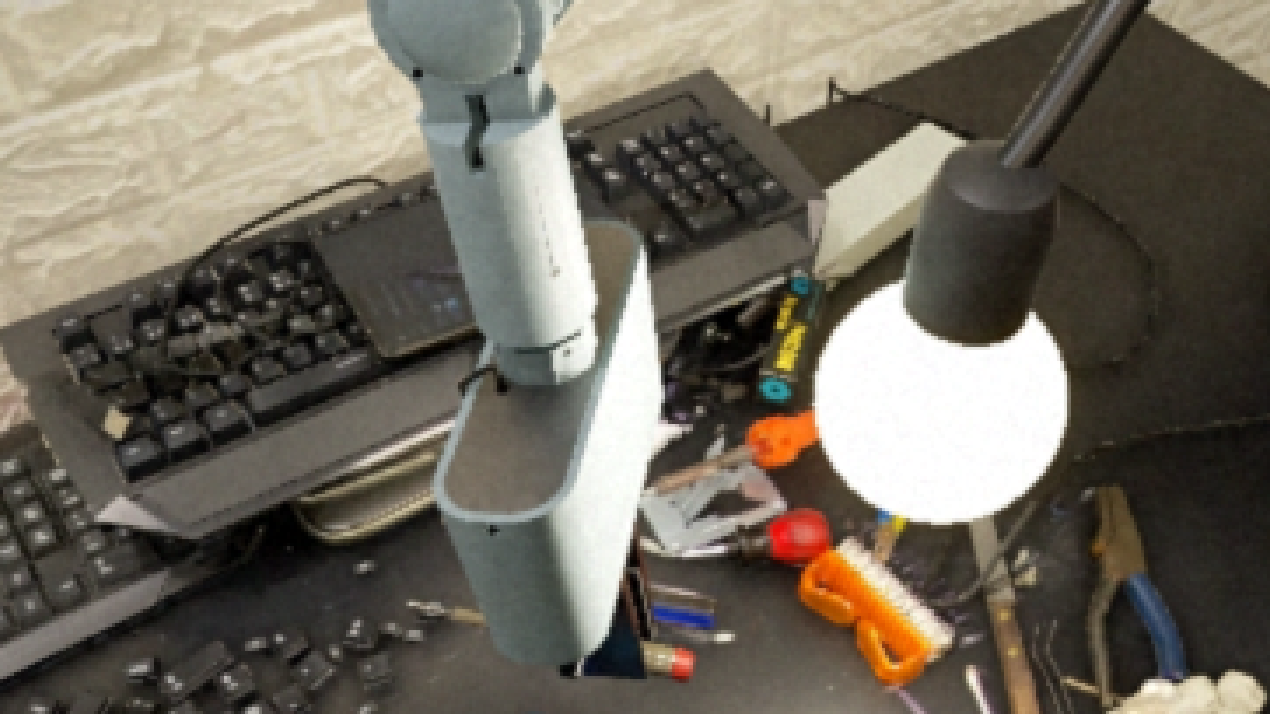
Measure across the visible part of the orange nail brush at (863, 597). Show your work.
Physical span ≈ 8.3 cm
Opposite edges: (822, 556), (926, 661)
Span in the image = √((926 − 822)² + (661 − 556)²) = 148 px
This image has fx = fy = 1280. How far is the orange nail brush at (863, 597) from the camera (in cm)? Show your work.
Depth = focal length × physical span / span in the image = 1280 × 8.3 / 148 = 71.8 cm
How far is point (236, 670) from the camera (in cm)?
67.2
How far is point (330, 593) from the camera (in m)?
0.716
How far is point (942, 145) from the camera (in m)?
0.946
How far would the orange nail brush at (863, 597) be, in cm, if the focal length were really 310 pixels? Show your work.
Depth = focal length × physical span / span in the image = 310 × 8.3 / 148 = 17.4 cm
